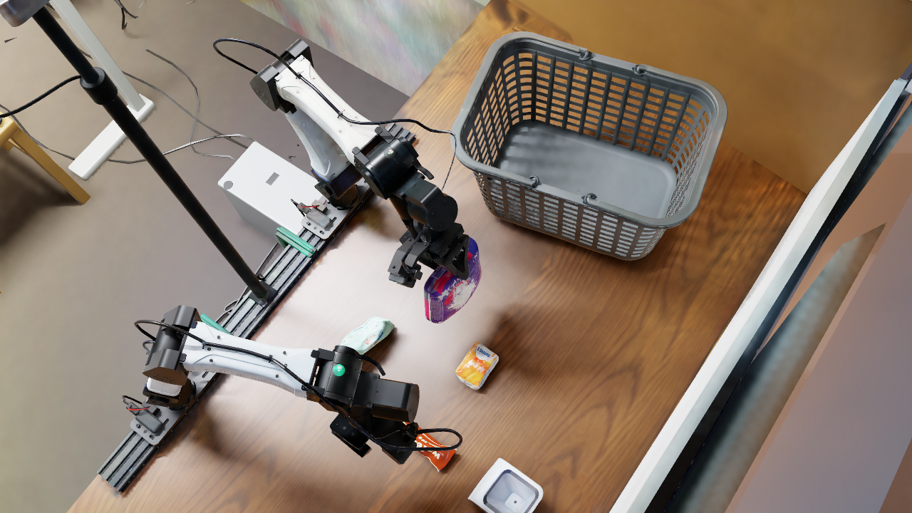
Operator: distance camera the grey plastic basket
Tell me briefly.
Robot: Roughly 1.38 m.
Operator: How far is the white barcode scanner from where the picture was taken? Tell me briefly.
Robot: It's about 1.42 m away.
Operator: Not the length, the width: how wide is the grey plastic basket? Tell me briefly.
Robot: Around 0.44 m, I'd say.
